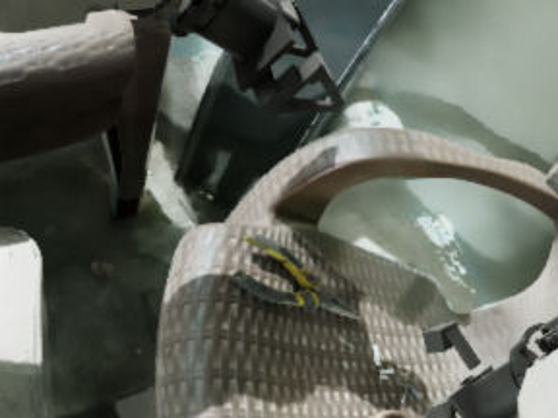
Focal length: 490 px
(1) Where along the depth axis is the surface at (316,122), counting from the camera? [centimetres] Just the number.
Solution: 82
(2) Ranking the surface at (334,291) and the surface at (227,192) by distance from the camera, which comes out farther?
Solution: surface at (227,192)
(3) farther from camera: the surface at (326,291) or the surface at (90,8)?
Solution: surface at (326,291)
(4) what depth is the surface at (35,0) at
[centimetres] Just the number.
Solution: 30
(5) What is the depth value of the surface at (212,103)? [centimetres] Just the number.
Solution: 93
